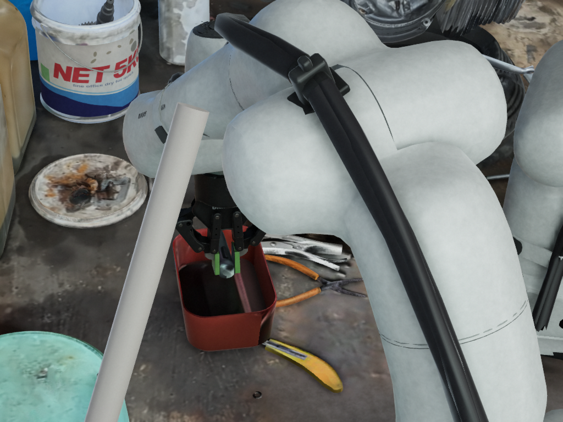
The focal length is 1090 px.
Input: At what distance from the camera does the silver locking pliers at <303, 250> appear? Reply in plain English.
Output: Measured from the camera, the silver locking pliers at <303, 250> is 1.65 meters away.
Input: what depth is the orange handled pliers at <308, 271> at
Reply in plain English.
Output: The range from the camera to the orange handled pliers at <308, 271> is 1.60 meters.
Input: which of the yellow utility knife at <281, 348> and point <245, 177> does the camera see from farther away
Reply in plain English.
Output: Of the yellow utility knife at <281, 348> and point <245, 177>, the camera is farther from the yellow utility knife at <281, 348>.
Input: what depth is point <294, 359> at
Reply in plain English.
Output: Point <294, 359> appears at a camera distance of 1.46 meters.
Input: depth of point <529, 360>
Reply in plain English.
Output: The distance from the camera to point <529, 360> is 0.77 meters.
Input: the depth at the white stained round plate at <94, 175>? Reply in plain English.
Output: The camera sees the white stained round plate at <94, 175> at a depth of 1.78 meters.
Input: So how far away from us is point <31, 188> in this picture? Reply in plain English.
Output: The range from the camera to point <31, 188> is 1.74 meters.
Input: For point <551, 112> and point <86, 51>, which is farther from the camera? Reply in plain English.
Output: Checking point <551, 112> against point <86, 51>, the farther from the camera turns out to be point <86, 51>.
